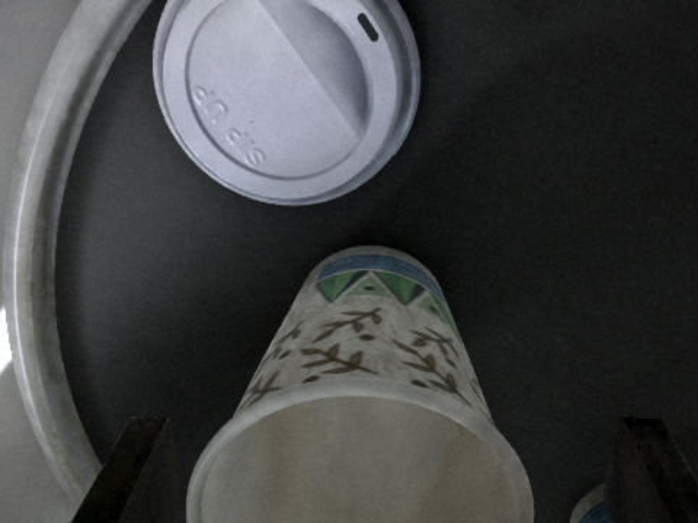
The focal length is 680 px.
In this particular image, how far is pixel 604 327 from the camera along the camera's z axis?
276 millimetres

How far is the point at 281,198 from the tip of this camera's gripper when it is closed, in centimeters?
11.6

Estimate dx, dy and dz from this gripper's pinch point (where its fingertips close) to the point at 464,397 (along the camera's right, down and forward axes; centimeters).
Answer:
(2.0, 0.4, 2.9)

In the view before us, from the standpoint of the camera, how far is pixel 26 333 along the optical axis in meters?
0.278

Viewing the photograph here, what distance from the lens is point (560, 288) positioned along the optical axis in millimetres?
269

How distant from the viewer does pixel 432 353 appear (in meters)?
0.187

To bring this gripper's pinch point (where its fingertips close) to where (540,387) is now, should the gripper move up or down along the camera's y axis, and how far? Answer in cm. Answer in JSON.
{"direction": "down", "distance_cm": 2.3}

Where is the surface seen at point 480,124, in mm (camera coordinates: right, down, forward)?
(48, -50, 243)

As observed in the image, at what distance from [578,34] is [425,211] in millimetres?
82

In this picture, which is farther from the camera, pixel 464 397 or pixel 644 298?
pixel 644 298

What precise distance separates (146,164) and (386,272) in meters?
0.098

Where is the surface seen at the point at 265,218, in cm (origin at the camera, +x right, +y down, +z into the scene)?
(-3.2, -1.6, 26.4)

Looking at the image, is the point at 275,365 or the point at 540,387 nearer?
the point at 275,365

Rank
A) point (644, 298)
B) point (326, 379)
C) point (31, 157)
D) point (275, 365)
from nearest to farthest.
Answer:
point (326, 379)
point (275, 365)
point (31, 157)
point (644, 298)

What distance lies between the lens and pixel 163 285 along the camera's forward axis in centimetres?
28.0

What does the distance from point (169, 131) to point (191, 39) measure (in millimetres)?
43

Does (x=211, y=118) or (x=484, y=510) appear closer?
(x=484, y=510)

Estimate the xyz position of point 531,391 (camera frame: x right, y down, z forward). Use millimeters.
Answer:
(79, 57, 291)

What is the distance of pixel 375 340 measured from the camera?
7.29 inches

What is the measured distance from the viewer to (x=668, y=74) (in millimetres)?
232

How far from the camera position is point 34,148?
24.4cm

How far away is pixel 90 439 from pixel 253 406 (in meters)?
0.183

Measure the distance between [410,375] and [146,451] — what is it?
7.0 centimetres

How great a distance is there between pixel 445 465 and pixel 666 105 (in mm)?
149

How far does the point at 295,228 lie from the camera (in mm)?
265

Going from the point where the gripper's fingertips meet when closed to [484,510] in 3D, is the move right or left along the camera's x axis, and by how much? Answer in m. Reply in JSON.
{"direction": "right", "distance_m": 0.030}

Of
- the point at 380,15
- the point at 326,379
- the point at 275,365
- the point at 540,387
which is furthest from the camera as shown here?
the point at 540,387
